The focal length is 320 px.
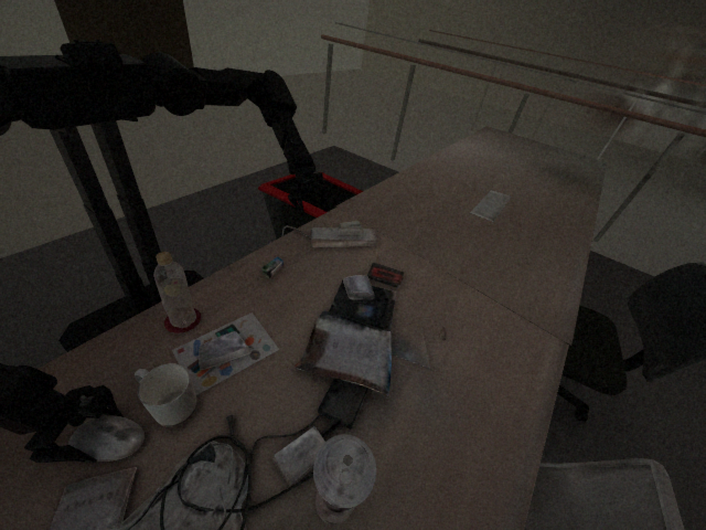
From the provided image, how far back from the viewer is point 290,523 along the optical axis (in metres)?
0.558

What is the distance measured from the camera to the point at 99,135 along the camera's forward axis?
0.884 meters

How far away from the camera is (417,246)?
4.123 feet

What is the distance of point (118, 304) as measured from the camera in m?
1.470

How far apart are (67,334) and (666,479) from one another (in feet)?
6.262

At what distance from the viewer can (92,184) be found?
2.945ft

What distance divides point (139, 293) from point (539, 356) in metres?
1.367

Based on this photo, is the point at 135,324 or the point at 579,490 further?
the point at 135,324

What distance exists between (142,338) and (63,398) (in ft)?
0.832

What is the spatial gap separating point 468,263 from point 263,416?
35.18 inches

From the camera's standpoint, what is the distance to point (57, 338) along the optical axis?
61.62 inches

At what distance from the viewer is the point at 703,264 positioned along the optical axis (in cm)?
125.0

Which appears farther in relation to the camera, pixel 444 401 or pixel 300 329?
pixel 300 329

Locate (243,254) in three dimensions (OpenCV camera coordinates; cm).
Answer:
(-76.9, -7.3, 222.0)

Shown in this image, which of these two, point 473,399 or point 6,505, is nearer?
point 6,505

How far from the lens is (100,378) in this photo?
0.707 metres

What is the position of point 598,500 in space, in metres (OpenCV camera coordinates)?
(0.483, 0.463, 0.624)
